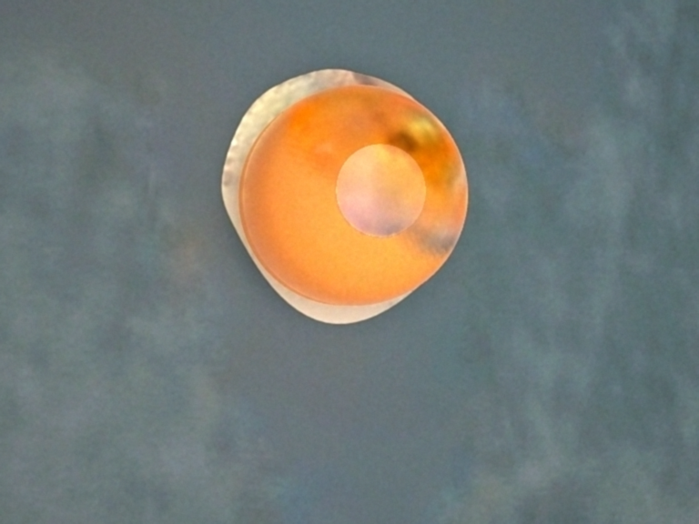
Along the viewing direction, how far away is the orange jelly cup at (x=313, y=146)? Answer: roughly 4.8 inches
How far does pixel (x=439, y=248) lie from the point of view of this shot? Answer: roughly 5.2 inches
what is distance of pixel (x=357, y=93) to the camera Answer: roughly 5.0 inches
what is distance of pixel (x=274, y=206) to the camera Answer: roughly 4.9 inches
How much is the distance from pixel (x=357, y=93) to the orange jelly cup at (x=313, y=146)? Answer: roughly 0.8 inches
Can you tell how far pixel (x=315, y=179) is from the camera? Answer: roughly 4.7 inches
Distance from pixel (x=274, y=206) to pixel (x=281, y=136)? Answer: roughly 0.7 inches
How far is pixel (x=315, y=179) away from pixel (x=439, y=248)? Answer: roughly 1.5 inches
